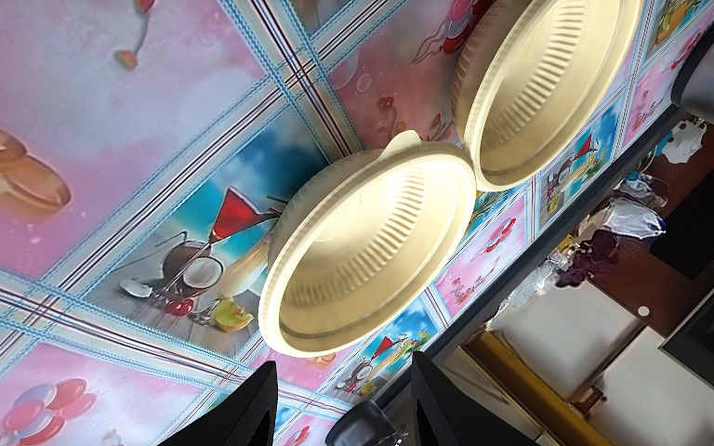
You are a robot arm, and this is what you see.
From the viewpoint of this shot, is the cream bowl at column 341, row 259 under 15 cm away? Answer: no
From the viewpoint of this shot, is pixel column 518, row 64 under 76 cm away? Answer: yes
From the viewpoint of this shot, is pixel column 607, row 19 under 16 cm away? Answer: no
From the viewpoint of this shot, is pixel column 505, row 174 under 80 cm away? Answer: yes
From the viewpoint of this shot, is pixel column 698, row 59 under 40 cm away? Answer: no
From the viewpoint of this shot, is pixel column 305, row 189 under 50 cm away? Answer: yes
